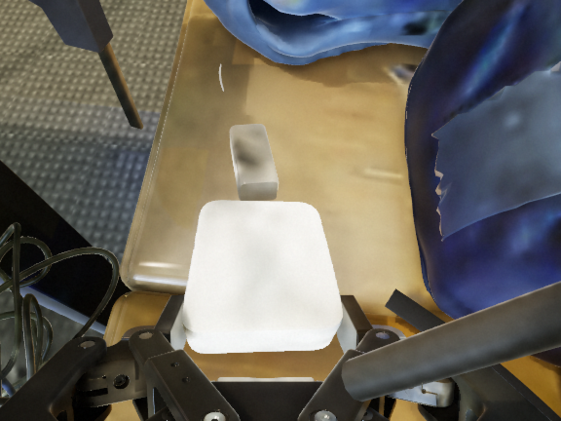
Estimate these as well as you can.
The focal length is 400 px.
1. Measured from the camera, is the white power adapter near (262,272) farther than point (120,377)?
yes
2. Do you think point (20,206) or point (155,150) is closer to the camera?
point (20,206)
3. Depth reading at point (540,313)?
about 1.5 inches
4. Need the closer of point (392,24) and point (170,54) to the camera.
point (392,24)
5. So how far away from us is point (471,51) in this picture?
about 14.3 inches
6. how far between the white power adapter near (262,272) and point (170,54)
about 42.8 inches
